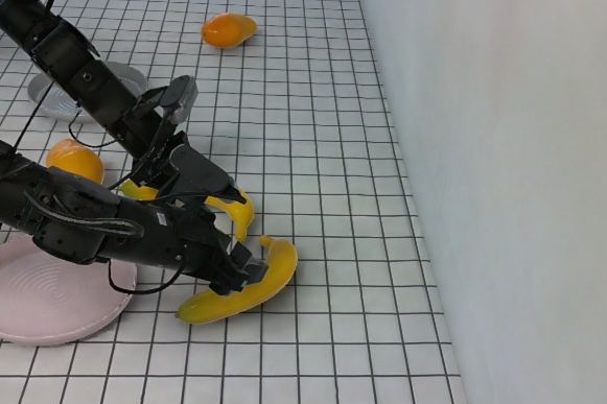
**For this image, determine the depth of the orange mango seen at [214, 34]. (in metres) Tell me briefly.**
That's 1.4 m.

**Check whether the width of the orange mango seen at [214, 34] is under 0.082 m.**
Yep

